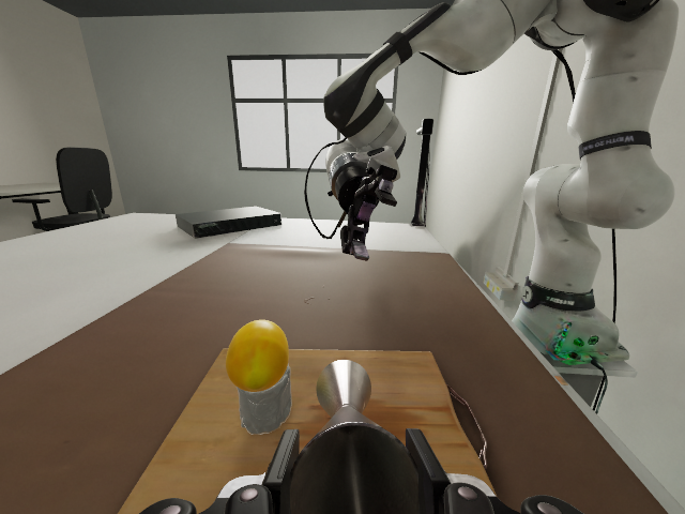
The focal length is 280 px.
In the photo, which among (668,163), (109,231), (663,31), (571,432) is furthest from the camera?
(109,231)

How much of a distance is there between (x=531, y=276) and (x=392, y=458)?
0.643m

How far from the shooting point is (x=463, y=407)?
1.163 feet

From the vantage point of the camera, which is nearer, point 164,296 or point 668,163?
point 164,296

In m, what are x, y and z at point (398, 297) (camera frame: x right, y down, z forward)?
(0.130, 0.093, 0.640)

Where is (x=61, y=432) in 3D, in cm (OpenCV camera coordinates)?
(-31.9, 19.9, 31.4)

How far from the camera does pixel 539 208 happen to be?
587 millimetres

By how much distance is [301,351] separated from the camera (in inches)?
16.98

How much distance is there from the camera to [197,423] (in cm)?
31.2

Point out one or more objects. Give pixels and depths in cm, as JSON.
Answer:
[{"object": "flat electronic box", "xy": [210, 227], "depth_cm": 109.4}, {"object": "yellow lemon", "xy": [269, 354], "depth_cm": 26.9}]

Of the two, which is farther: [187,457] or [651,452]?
[651,452]

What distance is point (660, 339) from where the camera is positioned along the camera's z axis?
814 millimetres

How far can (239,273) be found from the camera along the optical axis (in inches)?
29.61

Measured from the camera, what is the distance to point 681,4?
801 millimetres

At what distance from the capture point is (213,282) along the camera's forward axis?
697mm

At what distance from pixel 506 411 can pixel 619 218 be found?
1.208ft

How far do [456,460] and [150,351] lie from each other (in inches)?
18.12

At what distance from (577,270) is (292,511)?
657mm
